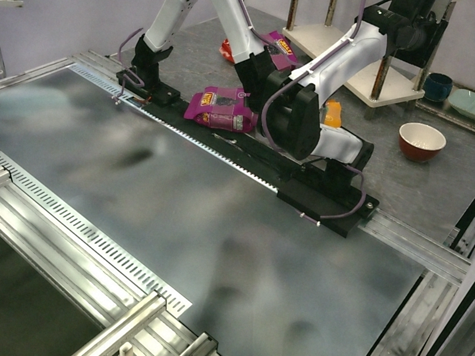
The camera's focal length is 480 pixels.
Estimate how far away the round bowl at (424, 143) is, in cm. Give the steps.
Actual span ≈ 11.4 cm
Edges: (398, 143), (445, 143)
Span in the image = 445 - 398 = 47 px
Distance = focal length · actual span / span in the image = 480 · 11.4 / 47 = 116.4 cm
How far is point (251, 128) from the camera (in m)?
1.25
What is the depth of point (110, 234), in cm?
94.1
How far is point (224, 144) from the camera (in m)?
1.21
